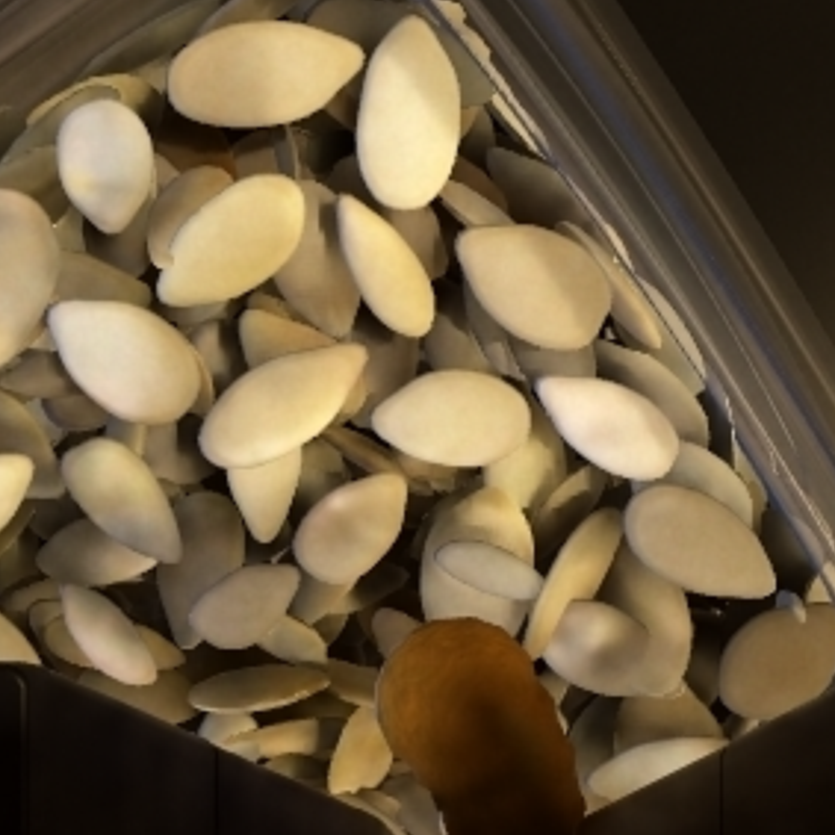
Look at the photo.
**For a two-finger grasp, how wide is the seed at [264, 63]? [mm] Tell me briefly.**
About 10 mm.

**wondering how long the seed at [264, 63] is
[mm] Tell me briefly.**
Around 18 mm long.

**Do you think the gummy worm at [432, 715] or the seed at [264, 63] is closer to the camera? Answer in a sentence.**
It's the gummy worm.

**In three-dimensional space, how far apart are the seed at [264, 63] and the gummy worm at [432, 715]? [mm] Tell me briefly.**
About 72 mm, straight-line.

